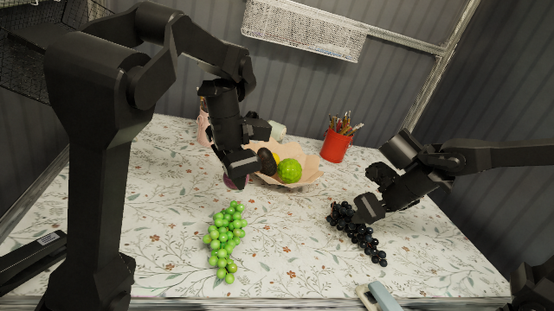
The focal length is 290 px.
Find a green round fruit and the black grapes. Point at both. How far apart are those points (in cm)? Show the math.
Green round fruit: pixel (290, 175), depth ≈ 82.3 cm
Black grapes: pixel (343, 216), depth ≈ 75.0 cm
Difference across the image ≈ 16.6 cm
Depth difference = 82.3 - 75.0 = 7.3 cm
Total distance = sqrt(difference across the image^2 + depth difference^2) = sqrt(16.6^2 + 7.3^2) = 18.1 cm
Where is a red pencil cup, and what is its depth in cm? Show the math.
Position in the image: (331, 149)
Edges: (323, 141), (347, 149)
Apparent size = sqrt((347 - 323)^2 + (149 - 141)^2) = 25 px
True size ≈ 8.9 cm
Depth = focal length * true size / apparent size = 290 * 8.9 / 25 = 103.2 cm
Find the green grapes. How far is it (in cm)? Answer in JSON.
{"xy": [232, 219], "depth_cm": 64.5}
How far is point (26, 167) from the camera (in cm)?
65.7
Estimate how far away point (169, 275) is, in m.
0.530
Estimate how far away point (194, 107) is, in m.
1.108
